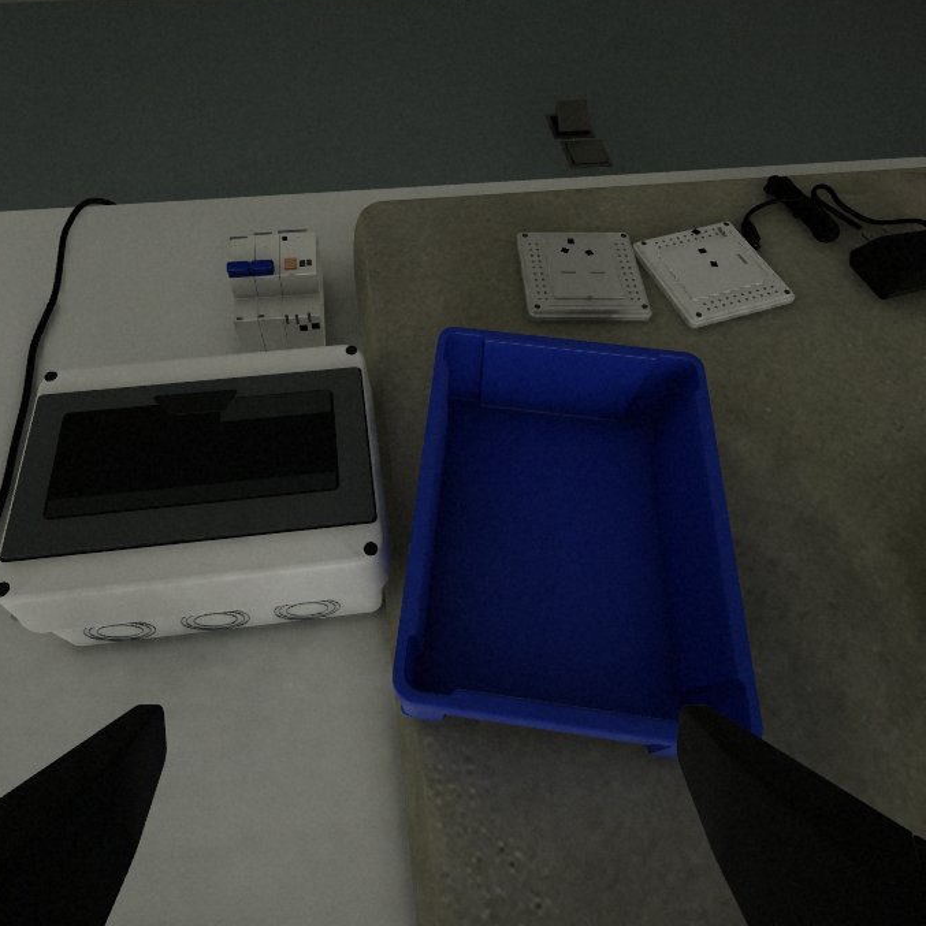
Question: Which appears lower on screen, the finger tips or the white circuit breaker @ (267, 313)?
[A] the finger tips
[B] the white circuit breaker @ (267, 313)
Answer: A

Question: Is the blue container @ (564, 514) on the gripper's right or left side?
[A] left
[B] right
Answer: B

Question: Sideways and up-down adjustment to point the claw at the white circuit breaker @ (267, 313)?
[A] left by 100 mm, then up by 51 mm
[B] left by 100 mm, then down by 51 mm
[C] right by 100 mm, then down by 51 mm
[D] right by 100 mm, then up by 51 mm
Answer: A

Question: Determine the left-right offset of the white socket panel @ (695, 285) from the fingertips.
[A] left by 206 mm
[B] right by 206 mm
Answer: B

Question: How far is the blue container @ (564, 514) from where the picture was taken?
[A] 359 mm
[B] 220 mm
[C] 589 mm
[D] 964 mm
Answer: A

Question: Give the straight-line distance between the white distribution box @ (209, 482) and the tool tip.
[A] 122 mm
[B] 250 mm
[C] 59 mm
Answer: B

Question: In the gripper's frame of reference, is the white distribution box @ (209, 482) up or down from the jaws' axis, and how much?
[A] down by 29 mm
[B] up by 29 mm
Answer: A

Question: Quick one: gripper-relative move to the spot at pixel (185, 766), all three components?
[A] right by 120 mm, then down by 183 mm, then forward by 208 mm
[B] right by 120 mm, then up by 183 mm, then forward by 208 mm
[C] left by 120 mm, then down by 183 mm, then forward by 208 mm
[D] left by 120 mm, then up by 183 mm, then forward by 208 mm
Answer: C

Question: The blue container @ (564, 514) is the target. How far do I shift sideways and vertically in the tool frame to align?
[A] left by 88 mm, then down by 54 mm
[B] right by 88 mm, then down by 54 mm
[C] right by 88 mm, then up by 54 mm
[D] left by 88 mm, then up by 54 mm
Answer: B

